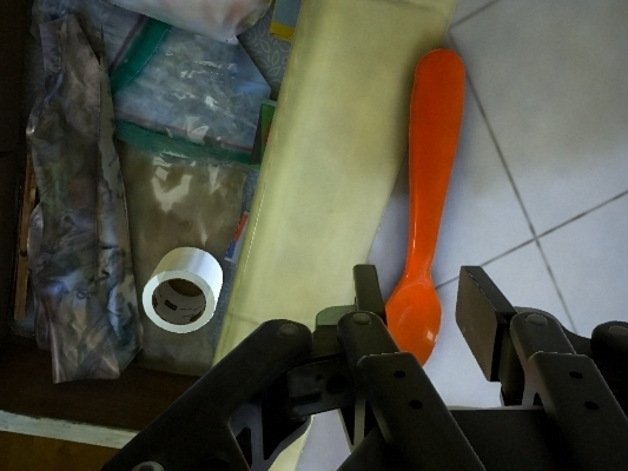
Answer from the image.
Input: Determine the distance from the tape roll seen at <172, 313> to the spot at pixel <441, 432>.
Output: 0.373 m
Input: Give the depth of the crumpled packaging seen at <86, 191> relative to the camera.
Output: 0.399 m
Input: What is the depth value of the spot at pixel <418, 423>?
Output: 0.082 m
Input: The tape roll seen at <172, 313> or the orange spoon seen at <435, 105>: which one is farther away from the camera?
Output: The tape roll
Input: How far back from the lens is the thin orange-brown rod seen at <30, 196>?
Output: 0.411 m
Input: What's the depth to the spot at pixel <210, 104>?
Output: 0.396 m
